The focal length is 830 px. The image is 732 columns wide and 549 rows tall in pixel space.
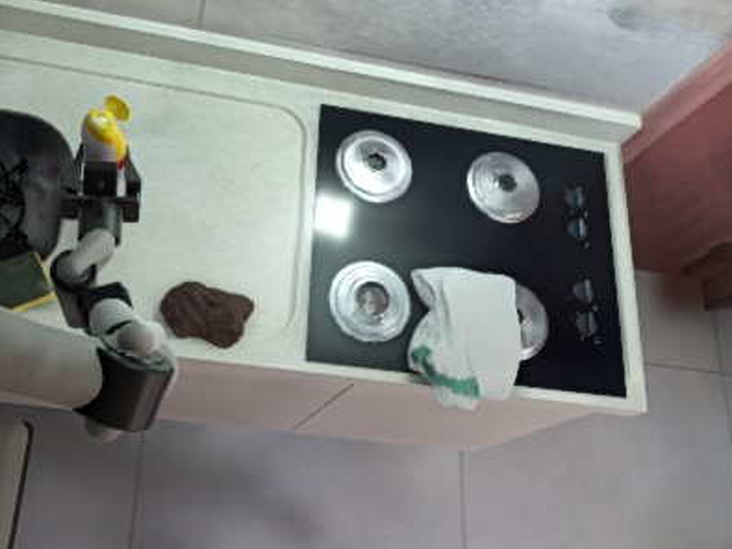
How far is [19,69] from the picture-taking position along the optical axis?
1.339 m

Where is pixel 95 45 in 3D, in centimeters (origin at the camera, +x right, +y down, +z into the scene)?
(-46.7, -39.5, 138.2)

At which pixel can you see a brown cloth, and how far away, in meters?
(186, 308), 1.268 meters

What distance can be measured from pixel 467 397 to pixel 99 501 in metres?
1.010

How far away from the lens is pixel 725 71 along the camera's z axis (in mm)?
1441

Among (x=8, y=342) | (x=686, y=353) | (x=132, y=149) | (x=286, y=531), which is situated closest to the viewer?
(x=8, y=342)

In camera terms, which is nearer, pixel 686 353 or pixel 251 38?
pixel 251 38

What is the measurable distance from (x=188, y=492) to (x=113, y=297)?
108.9 centimetres

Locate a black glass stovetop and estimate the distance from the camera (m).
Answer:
(553, 191), 1.563 m

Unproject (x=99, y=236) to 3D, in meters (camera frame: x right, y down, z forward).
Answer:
(-0.342, -0.049, 1.036)

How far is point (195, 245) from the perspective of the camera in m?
1.331

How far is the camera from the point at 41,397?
71.5 cm

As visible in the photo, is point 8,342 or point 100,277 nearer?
point 8,342

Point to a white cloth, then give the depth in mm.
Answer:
[458, 344], 1361 mm

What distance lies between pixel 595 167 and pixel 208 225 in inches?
29.57

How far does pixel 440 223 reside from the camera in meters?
1.470

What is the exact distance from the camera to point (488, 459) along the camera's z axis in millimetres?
2235

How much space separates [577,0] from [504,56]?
0.170 meters

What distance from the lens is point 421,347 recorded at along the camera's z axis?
4.428 ft

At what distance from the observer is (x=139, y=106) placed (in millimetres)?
1382
